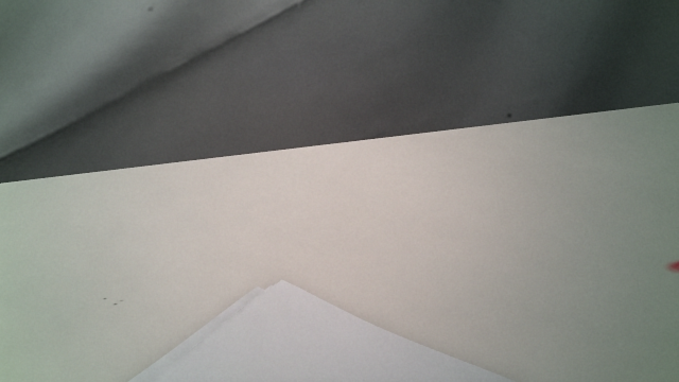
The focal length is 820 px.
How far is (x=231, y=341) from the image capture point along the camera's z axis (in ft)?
1.489

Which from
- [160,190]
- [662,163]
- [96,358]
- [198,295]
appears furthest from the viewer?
[662,163]

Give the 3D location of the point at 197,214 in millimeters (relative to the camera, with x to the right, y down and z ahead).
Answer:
(-106, 18, 611)

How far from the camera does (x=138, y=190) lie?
2.121 ft

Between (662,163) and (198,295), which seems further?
(662,163)

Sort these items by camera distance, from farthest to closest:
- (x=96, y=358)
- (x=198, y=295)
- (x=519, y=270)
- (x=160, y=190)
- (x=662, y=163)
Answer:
1. (x=662, y=163)
2. (x=160, y=190)
3. (x=519, y=270)
4. (x=198, y=295)
5. (x=96, y=358)

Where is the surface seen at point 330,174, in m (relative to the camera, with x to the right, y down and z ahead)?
(-0.008, -0.014, 0.684)

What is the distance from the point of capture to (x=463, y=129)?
786 mm

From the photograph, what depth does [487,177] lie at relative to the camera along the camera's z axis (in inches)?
27.04

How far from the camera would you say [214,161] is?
701 mm

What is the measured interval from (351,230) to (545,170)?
0.677ft

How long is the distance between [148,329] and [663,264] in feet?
1.140

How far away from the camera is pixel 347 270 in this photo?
21.47 inches

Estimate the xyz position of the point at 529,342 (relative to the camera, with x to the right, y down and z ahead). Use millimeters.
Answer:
(111, 88, 478)

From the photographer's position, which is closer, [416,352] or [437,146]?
[416,352]

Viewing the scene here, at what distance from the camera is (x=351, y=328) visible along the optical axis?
0.471m

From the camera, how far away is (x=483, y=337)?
480mm

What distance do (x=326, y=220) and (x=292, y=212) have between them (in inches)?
1.10

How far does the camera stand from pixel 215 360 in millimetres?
440

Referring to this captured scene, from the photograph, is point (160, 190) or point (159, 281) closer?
point (159, 281)

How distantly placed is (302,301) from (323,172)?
21.6cm

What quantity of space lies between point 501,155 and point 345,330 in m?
0.318

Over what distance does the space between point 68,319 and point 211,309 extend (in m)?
0.084
